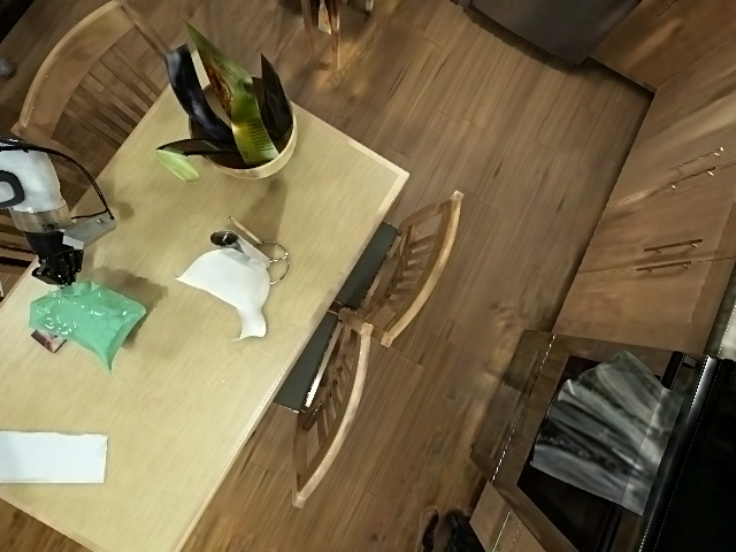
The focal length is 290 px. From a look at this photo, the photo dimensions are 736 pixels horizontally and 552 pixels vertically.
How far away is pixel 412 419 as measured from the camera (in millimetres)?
1562

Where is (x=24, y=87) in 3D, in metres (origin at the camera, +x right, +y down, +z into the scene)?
(-1.867, -1.022, 1.574)

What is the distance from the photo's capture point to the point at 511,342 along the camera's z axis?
164.3cm

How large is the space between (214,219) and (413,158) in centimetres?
124.4

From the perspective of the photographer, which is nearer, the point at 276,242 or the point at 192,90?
the point at 192,90

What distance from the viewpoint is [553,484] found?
3.356 ft

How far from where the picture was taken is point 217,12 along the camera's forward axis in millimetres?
1698

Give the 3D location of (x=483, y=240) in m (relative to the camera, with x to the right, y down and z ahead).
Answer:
(0.674, -0.204, 1.688)

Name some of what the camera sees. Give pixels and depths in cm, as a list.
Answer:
- snack packet (175,152): 63.2 cm
- wooden chair (383,234): 120.1 cm
- white paper sheet (32,466): 73.4 cm

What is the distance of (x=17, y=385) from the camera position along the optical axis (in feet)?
2.463

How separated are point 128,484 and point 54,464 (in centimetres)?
19.0

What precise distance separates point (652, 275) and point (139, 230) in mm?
1851

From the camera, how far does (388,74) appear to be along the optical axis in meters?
1.742

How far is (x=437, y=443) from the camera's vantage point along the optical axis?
5.119 feet

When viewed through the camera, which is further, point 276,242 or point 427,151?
point 427,151

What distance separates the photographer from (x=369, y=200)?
2.847ft

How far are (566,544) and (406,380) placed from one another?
837mm

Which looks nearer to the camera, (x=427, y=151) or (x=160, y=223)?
(x=160, y=223)
